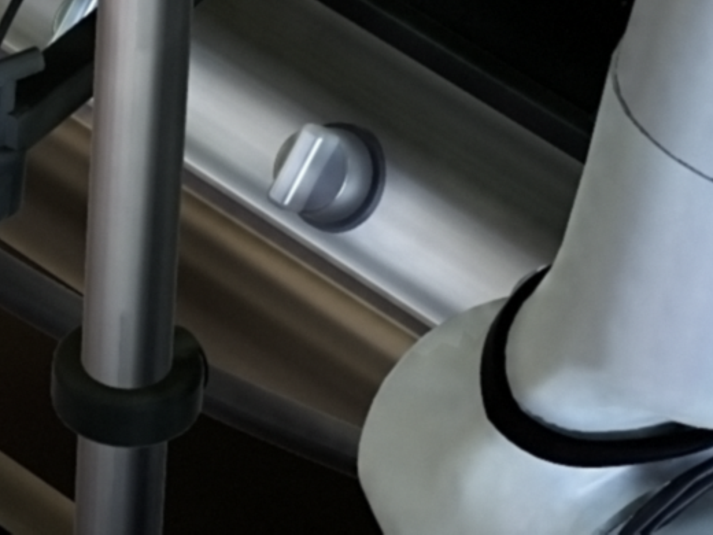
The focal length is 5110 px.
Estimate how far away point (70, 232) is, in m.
2.451
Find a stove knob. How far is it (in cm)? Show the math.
Position in the image: (333, 162)
Edge pixels: (275, 161), (370, 184)
Size in the image = sqrt((370 - 275)**2 + (184 - 161)**2) = 98 px
True size ~ 4.4 cm
Distance = focal length * true size / size in the image = 5110 * 4.4 / 98 = 229.4 cm
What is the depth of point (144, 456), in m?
1.812
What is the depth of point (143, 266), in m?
1.759
